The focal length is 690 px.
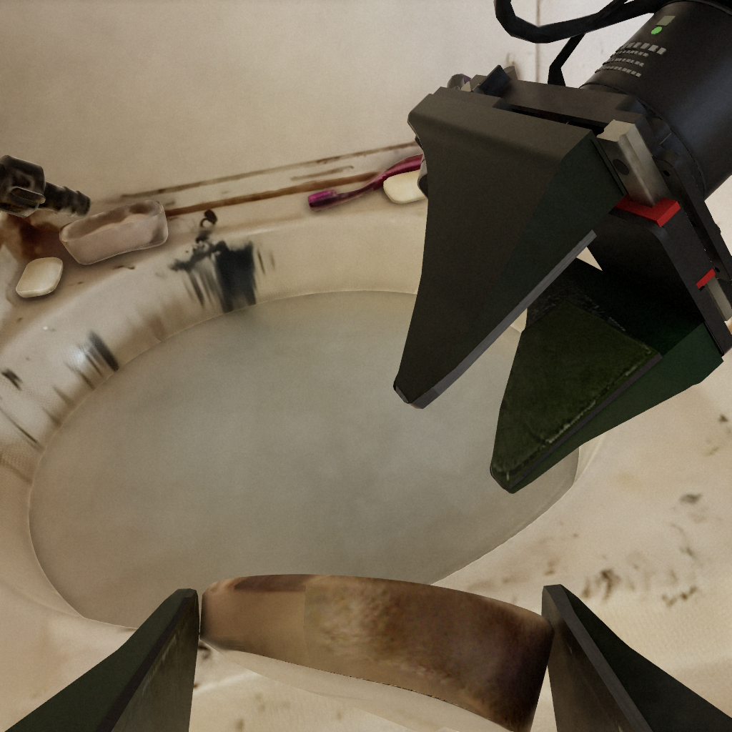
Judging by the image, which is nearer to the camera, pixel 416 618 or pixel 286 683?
pixel 416 618

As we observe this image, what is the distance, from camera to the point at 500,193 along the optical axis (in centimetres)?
18.9

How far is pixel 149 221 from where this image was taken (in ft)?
2.147

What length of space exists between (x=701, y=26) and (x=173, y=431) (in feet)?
1.481

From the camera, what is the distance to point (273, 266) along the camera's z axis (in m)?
0.705

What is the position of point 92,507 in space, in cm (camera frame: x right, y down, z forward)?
(-19.3, 10.0, 48.9)

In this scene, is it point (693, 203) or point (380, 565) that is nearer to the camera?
point (693, 203)

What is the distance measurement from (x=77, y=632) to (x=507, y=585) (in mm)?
200

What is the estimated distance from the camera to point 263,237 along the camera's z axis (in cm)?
69.7

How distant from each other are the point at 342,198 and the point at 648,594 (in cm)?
50.2

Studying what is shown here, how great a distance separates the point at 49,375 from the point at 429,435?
1.064ft

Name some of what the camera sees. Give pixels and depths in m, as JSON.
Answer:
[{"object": "wall tap", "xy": [27, 189], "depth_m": 0.321}, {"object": "dark pink toothbrush", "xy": [407, 164], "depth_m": 0.712}, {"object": "round container", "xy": [362, 658], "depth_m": 0.123}, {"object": "translucent soap dish", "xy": [109, 241], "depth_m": 0.651}]

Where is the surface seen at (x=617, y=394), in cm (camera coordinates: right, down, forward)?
(7.7, 0.9, 21.3)

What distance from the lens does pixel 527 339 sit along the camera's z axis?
0.249 metres

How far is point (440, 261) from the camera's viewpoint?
206mm

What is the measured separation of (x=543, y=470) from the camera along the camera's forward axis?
0.217m

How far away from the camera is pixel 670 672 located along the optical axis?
11.90 inches

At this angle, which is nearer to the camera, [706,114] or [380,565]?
[706,114]
